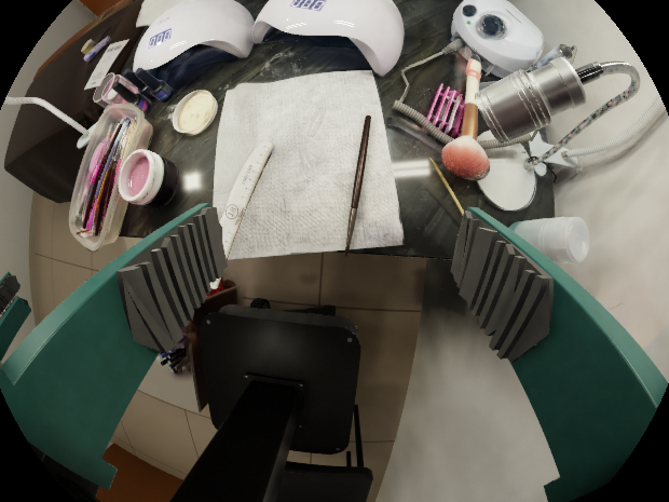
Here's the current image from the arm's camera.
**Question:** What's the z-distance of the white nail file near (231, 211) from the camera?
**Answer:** 9.9 inches

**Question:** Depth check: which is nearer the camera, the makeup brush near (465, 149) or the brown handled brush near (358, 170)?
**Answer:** The makeup brush

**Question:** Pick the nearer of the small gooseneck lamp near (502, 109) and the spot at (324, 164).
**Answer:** The small gooseneck lamp near (502, 109)

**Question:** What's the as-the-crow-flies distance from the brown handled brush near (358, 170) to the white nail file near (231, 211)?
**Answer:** 5.6 inches

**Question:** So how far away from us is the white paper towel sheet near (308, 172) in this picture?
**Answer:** 9.9 inches

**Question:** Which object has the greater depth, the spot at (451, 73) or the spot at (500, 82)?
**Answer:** The spot at (451, 73)

